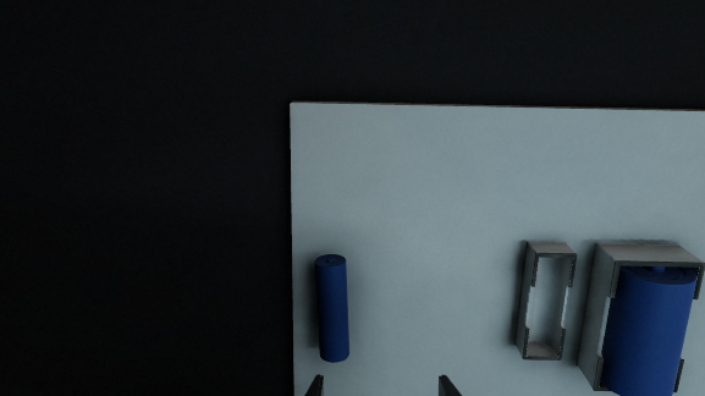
[request] The thin blue cylinder at pixel x=336, y=289 is how far from the camera?
[reply] 9.8 inches
[request] Tell me the distance from the camera to pixel x=406, y=0.
[reply] 9.1 inches
[request] How far off is pixel x=130, y=34 from whoever took this picture?
[reply] 9.3 inches
[request] What's the range from the camera to the large blue cylinder at pixel x=640, y=347?
[reply] 9.3 inches
[request] Estimate the camera's range to pixel x=213, y=95.
[reply] 9.6 inches
[request] What's the depth of pixel x=631, y=65 in this frame?
[reply] 9.4 inches
